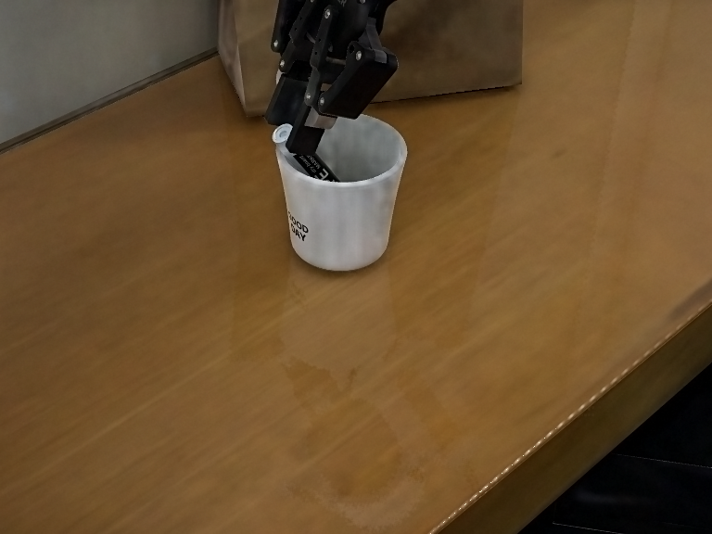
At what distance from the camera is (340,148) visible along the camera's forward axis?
3.209ft

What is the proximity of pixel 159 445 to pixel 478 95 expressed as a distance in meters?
0.492

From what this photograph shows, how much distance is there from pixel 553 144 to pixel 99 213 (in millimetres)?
390

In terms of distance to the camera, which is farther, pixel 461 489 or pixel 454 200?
pixel 454 200

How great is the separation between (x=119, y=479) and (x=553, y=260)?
0.376 m

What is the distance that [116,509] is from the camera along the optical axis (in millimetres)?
784

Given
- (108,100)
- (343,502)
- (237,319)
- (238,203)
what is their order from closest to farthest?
(343,502) < (237,319) < (238,203) < (108,100)

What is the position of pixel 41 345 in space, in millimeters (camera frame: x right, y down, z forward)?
(-221, 55, 894)

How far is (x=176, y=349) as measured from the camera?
2.933 ft

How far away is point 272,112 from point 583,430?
1.026 ft

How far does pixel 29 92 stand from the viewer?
107.9 cm

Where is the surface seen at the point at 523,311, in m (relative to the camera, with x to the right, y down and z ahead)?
(0.122, 0.033, 0.933)

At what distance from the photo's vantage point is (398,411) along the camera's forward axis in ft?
2.800

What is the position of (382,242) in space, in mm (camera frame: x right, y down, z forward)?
(20, -19, 960)

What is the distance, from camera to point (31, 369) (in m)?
0.876

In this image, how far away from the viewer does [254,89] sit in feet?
3.614

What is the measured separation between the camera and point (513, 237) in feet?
3.281

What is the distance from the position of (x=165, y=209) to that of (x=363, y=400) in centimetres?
26.1

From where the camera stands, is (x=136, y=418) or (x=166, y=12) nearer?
(x=136, y=418)

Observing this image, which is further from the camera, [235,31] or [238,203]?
[235,31]

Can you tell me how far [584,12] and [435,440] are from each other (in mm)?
609

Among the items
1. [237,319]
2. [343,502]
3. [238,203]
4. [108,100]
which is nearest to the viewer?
[343,502]

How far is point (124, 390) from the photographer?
33.94 inches
